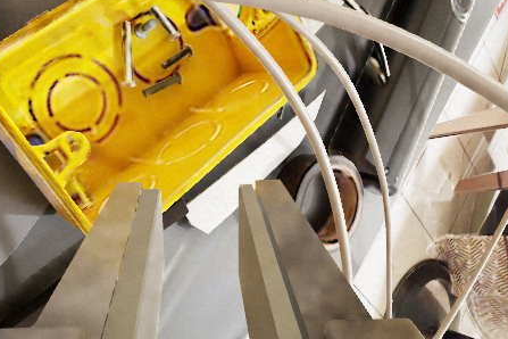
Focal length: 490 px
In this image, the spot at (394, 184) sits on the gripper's right.
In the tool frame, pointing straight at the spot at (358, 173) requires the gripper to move down.
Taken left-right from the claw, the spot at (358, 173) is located 8.2 centimeters to the right.
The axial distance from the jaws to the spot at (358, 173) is 15.5 centimeters.
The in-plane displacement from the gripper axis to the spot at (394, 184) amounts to 10.2 centimeters to the right and 5.4 centimeters down.
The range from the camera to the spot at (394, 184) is 25.0 centimeters.
